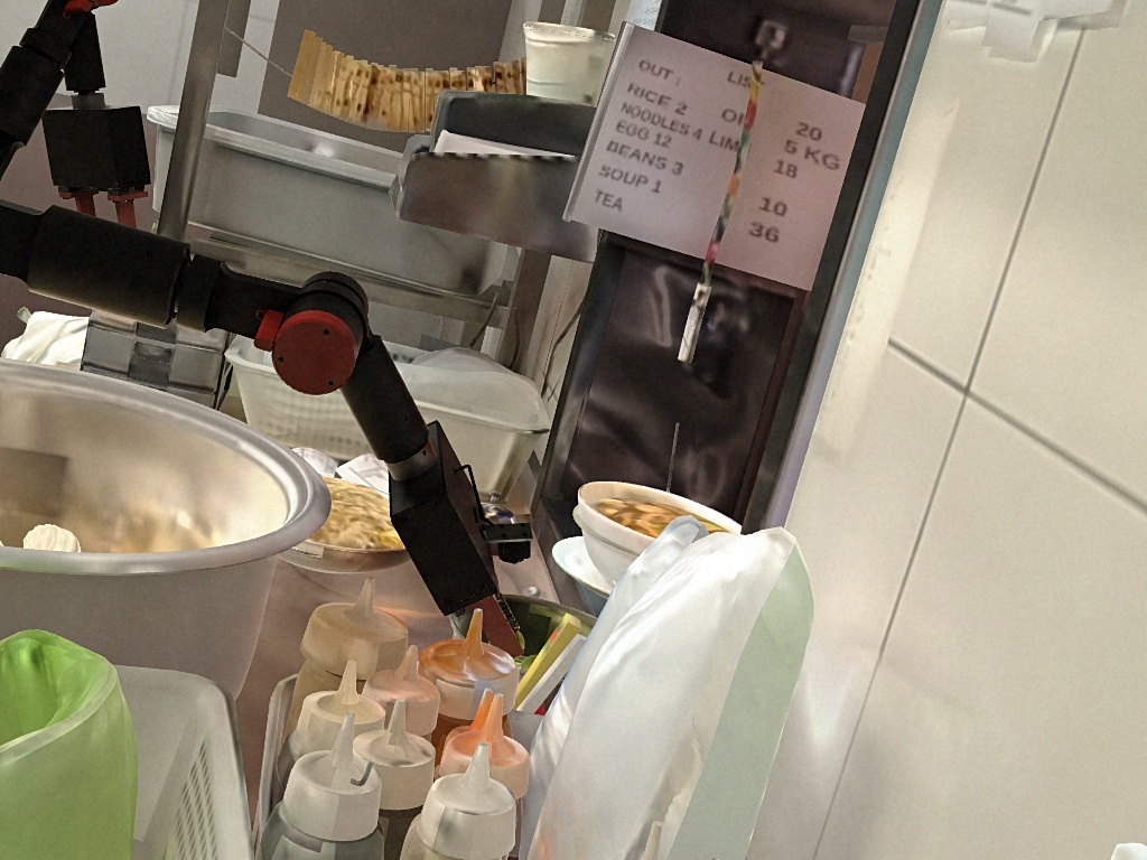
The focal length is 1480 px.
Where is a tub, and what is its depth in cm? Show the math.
Location: (549, 67)
Opposite edges: (526, 61), (604, 73)
Size in pixels = √((604 - 526)² + (73 - 61)²) = 79 px
Physical size ≈ 9.6 cm
Distance from the camera = focal length × physical size / size in pixels = 1480 × 9.6 / 79 = 179.8 cm
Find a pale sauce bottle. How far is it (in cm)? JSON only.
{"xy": [448, 815], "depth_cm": 78.2}
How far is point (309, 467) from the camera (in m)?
1.190
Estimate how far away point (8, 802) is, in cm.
71.7
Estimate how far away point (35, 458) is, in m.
1.274
